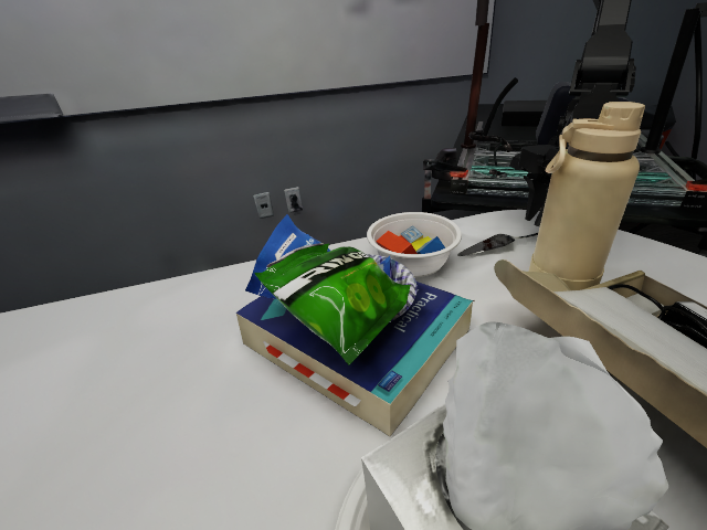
What distance is the spot at pixel (48, 325) from the camera at?
562 millimeters.

From where this photo was taken, how far away is the spot at pixel (271, 176)?
1672 millimeters.

How far does the white tissue at (550, 464) lie from the point of view of this shot?
150 millimeters.

I want to know how far the open cardboard box at (700, 410) is from the white tissue at (550, 464).
168 millimeters.

Tell me how far into the scene the metal cake server at (478, 246) sits, measured from the camera.
630 millimeters.

